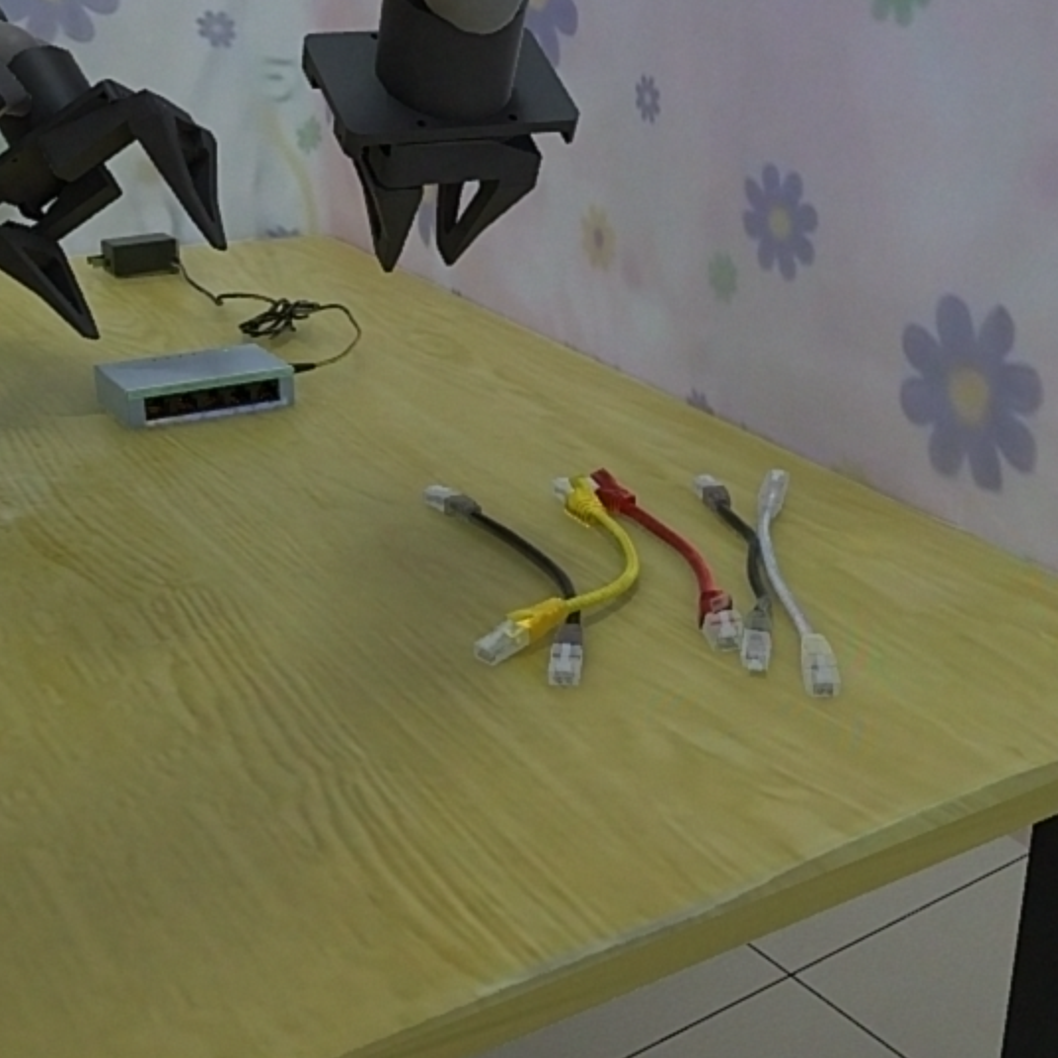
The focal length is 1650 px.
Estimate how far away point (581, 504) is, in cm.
84.2
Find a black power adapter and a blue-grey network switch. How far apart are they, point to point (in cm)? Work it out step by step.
Black power adapter: at (162, 257), depth ≈ 125.9 cm
Blue-grey network switch: at (133, 393), depth ≈ 92.9 cm
Offset across the image ≈ 17.7 cm
Depth offset = 125.9 - 92.9 = 33.0 cm
Total distance = √(offset across the image² + depth offset²) = √(17.7² + 33.0²) = 37.4 cm
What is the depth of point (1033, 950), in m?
0.784
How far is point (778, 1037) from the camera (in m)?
1.623
